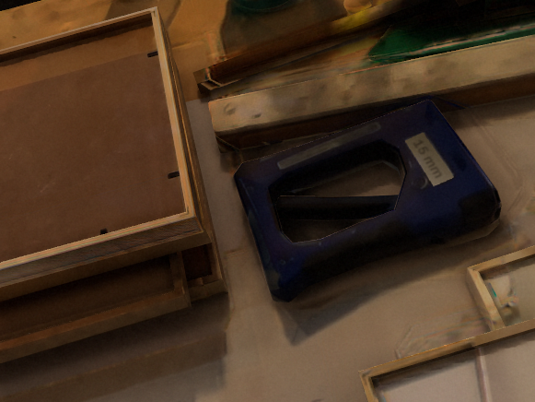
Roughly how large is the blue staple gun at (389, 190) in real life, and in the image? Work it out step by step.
Physical span ≈ 18.2 cm
Opposite edges: (252, 236), (476, 161)
Apparent span = sqrt((476 - 252)^2 + (236 - 161)^2) = 236 px
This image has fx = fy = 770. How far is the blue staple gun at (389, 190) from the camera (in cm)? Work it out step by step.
Distance = focal length * physical span / apparent span = 770 * 18.2 / 236 = 59.4 cm
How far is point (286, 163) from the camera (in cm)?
61.4
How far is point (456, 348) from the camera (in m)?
0.484
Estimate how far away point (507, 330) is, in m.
0.484
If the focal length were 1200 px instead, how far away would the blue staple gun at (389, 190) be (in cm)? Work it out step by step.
Distance = focal length * physical span / apparent span = 1200 * 18.2 / 236 = 92.5 cm
